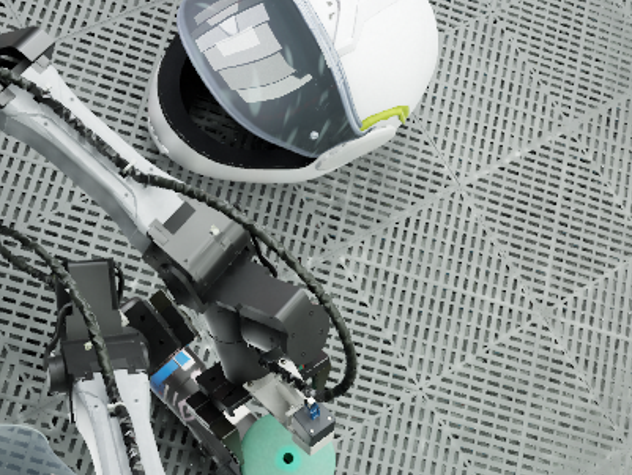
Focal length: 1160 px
which farther the point at (41, 63) vs the white helmet @ (342, 68):
The white helmet @ (342, 68).
which nearer the point at (336, 317) vs the point at (289, 216):
The point at (336, 317).
sensor-to-point at (155, 3) distance:
1.5 m.
the point at (87, 32) observed depth:
1.5 m.
